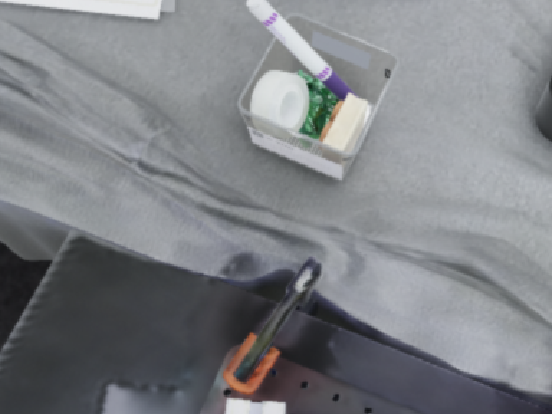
- Can you measure the white marker at column 272, row 19 to the surface at column 457, row 375 (centimeters)? Tell me briefly.
- approx 31.2 cm
- Tell me the distance between the camera and the white marker at column 272, row 19. Give it in centimeters. Tell me briefly.
- It's 59.5 cm away.
- For this image, determine the depth of the surface at column 485, row 355. Give it in centimeters. Tell me briefly.
- 58.8 cm.
- Looking at this photo, what's the depth of the surface at column 505, row 58 (centimeters)? Tell me briefly.
- Maybe 69.8 cm.
